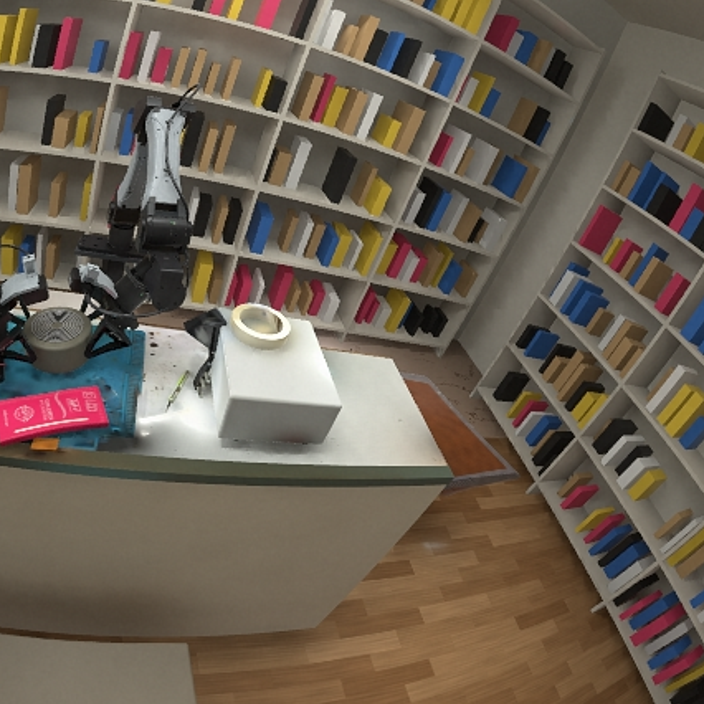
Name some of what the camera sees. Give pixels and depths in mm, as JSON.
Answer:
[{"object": "pink packet", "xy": [61, 417], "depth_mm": 601}, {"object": "white box", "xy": [245, 375], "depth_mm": 703}]

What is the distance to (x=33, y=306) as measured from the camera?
0.850 metres

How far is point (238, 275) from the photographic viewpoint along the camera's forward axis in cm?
235.9

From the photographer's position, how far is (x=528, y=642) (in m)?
1.506

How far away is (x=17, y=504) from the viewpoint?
59.5 centimetres

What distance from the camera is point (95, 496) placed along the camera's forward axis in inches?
24.85

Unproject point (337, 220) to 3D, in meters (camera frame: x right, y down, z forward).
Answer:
(-0.070, -0.691, 2.429)

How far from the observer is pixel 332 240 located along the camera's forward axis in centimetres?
225.1

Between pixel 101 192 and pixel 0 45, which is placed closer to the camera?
pixel 0 45

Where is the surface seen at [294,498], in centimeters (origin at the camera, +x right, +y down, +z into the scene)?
(-9.5, 24.7, 77.1)

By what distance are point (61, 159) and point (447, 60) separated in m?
1.805

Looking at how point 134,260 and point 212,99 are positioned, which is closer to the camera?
point 134,260

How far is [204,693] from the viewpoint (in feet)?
3.281

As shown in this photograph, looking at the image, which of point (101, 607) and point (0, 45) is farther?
point (0, 45)

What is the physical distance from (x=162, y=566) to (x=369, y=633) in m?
0.840

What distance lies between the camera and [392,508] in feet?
2.924

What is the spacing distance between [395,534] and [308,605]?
38.8 cm

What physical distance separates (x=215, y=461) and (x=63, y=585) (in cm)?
52.4
